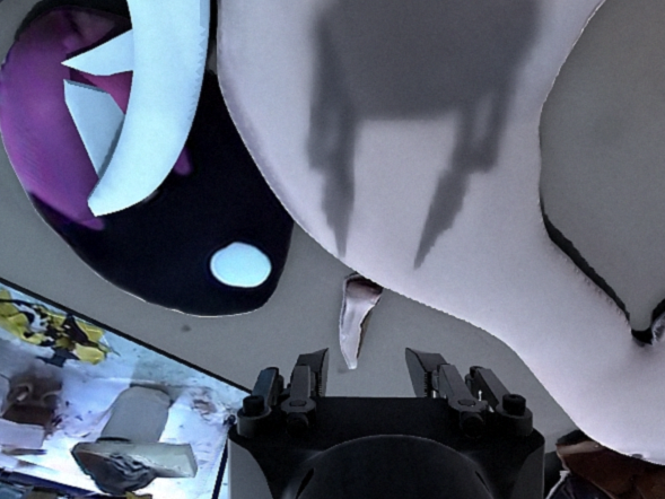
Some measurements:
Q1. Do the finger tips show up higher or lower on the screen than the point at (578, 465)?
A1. higher

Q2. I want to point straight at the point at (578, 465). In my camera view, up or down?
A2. down

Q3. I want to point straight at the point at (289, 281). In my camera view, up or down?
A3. up

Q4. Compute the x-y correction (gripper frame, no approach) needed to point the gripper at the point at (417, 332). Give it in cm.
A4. 4.6 cm to the right, 1.1 cm down

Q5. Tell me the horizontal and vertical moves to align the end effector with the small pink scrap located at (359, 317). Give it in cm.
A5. 0.3 cm to the left, 0.7 cm up

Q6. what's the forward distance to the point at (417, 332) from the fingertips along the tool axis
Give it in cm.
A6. 9.3 cm

